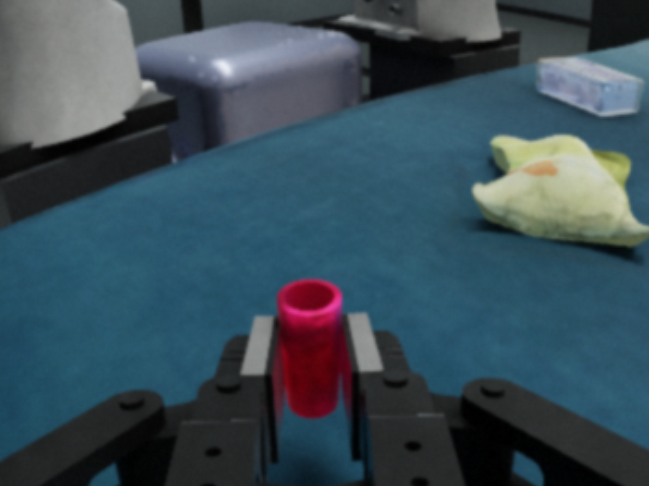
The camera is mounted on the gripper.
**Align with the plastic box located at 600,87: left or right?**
right

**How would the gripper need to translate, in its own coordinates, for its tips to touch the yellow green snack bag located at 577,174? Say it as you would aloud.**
right: one hundred thirty-one millimetres, up: thirty-three millimetres, forward: one hundred thirty-seven millimetres

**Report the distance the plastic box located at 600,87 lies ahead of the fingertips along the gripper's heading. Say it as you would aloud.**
three hundred thirty-nine millimetres

